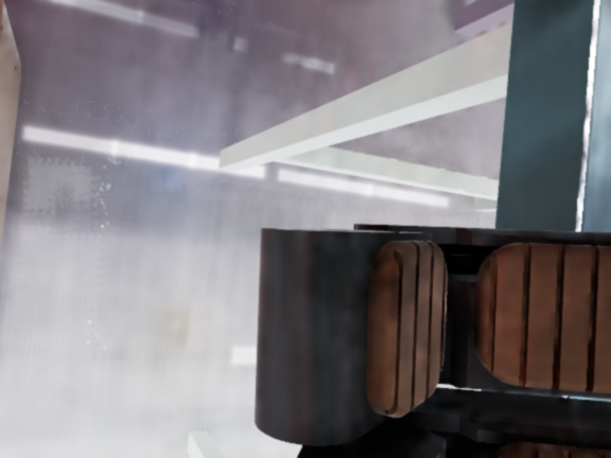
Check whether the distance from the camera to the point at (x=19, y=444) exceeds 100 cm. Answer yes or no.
No.
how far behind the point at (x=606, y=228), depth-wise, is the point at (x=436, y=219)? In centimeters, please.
88.8 cm.
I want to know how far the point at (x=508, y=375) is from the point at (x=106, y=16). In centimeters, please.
81.3 cm.
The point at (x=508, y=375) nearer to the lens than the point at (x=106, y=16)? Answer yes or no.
Yes.
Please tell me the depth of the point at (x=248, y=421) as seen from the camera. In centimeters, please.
84.3 cm.
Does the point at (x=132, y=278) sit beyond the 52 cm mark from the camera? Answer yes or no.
Yes.
